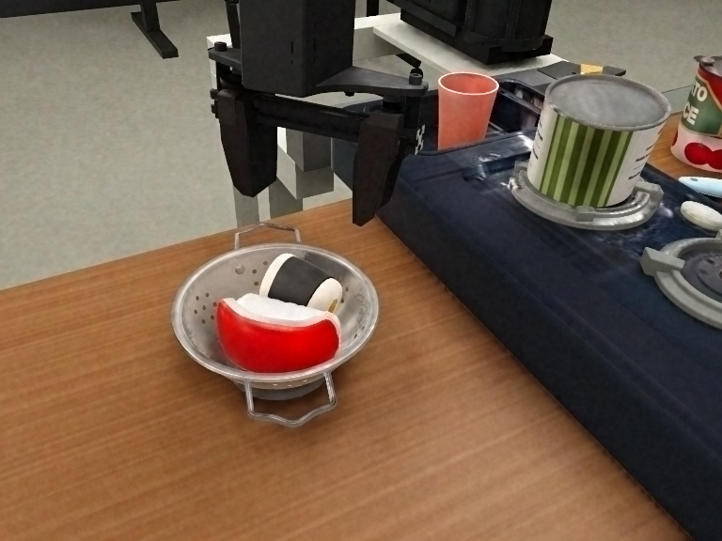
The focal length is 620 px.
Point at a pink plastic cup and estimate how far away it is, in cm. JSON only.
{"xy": [472, 96], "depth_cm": 42.2}
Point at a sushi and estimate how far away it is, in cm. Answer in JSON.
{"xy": [298, 284], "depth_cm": 30.1}
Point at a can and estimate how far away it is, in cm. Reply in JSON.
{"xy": [622, 124], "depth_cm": 32.6}
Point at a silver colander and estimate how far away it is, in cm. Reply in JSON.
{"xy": [229, 268], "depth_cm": 32.7}
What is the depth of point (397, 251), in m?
0.402
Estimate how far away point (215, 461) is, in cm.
27.3
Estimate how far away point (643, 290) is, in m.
0.307
